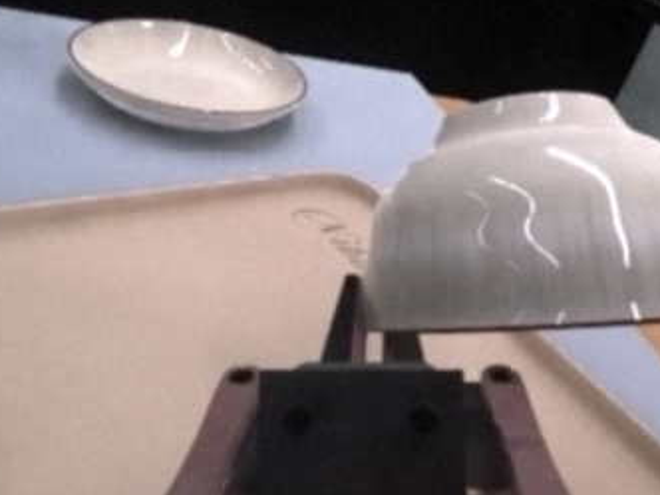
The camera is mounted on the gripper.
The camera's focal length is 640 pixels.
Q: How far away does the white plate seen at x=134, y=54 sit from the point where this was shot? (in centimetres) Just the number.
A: 54.2
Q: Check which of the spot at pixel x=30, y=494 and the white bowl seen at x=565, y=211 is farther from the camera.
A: spot at pixel x=30, y=494
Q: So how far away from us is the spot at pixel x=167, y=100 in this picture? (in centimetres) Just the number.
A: 48.9
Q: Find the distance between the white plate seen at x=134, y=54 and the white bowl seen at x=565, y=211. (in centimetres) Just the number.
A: 47.7
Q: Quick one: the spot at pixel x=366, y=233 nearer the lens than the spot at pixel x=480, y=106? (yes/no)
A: no
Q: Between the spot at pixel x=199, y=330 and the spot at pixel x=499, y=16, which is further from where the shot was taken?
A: spot at pixel x=499, y=16
